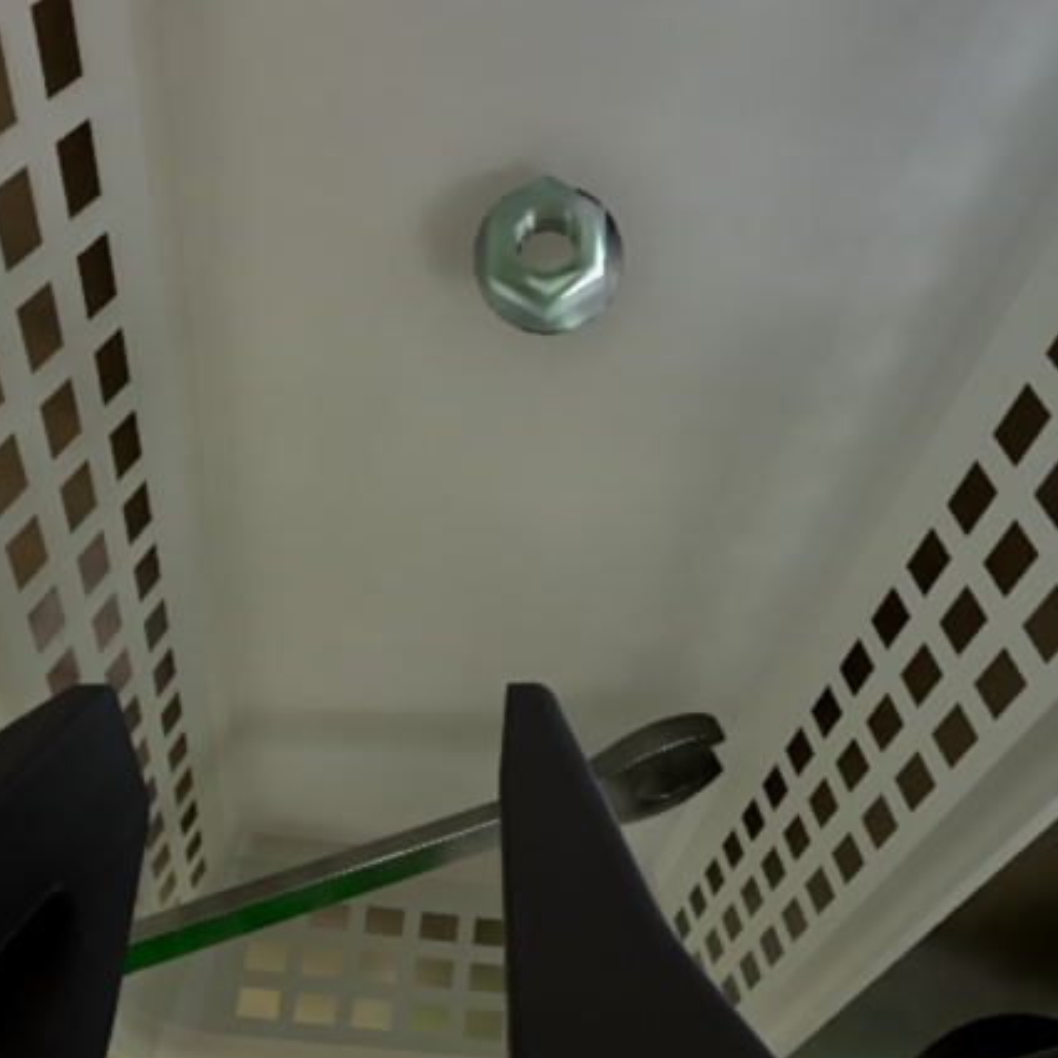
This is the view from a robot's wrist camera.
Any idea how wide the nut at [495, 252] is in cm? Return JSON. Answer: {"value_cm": 1.7}
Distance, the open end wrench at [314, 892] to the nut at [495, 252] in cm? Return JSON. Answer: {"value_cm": 11.1}
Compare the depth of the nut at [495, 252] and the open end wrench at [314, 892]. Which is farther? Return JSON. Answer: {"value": "open end wrench"}
